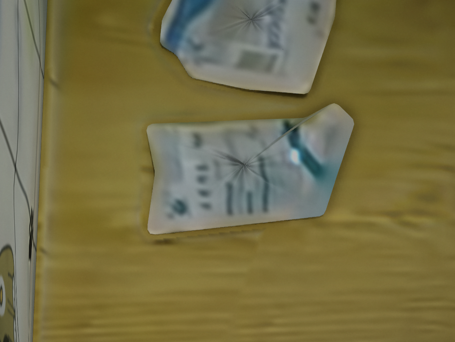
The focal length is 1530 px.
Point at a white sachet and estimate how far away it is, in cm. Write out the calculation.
Location: (258, 170)
Opposite edges: (154, 179), (342, 158)
Apparent span = √((342 - 154)² + (179 - 158)²) = 189 px
Actual span ≈ 12.2 cm
Depth = focal length × actual span / apparent span = 1530 × 12.2 / 189 = 98.8 cm
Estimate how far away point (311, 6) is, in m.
1.02
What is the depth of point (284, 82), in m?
1.00
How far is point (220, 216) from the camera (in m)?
0.97
